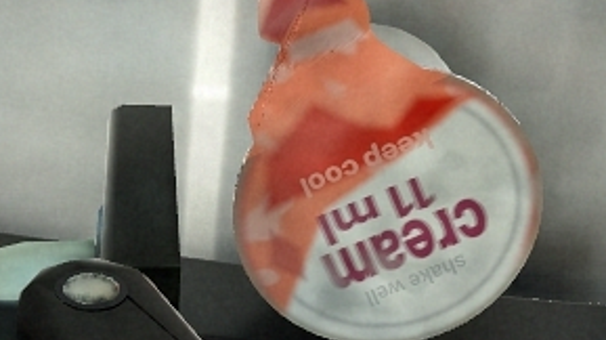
Input: Would the small creamer cup at (376,215) be more than 5 inches from the camera in this shot? Return a boolean.
Output: true
Input: Which is the more distant of the spot at (206,152) and the spot at (168,179)?
Output: the spot at (206,152)
Input: need distance the small creamer cup at (376,215) to the spot at (487,334)
Round it.
Output: approx. 1 inch
Input: how far apart the spot at (168,179) and the spot at (279,5)
Round it.
Output: approx. 1 inch
